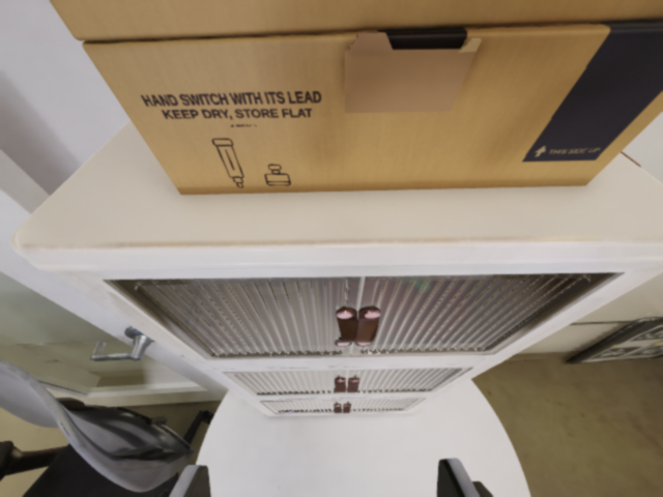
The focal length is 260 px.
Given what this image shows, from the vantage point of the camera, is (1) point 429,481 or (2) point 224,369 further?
(1) point 429,481

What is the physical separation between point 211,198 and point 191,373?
1.08 meters

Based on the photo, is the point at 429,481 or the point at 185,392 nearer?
the point at 429,481

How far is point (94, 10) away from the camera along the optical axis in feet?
0.35

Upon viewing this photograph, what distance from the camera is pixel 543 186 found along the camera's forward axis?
0.20 meters

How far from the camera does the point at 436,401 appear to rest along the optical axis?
0.82m

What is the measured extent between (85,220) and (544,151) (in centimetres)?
31.4

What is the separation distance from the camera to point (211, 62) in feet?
0.41

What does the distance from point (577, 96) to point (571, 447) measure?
6.402 ft

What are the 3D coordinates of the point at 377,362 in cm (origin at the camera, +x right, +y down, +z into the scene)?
(6.6, 16.5, 37.0)

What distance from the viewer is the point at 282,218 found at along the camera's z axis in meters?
0.18

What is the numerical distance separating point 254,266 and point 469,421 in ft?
3.06

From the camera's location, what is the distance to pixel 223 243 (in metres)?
0.16

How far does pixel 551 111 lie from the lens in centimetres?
15.0

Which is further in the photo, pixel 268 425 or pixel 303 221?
pixel 268 425

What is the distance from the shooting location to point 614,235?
16.6 centimetres

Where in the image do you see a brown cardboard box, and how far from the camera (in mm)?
(434, 114), 149 mm

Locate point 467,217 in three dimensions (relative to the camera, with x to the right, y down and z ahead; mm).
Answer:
(94, -21, 177)
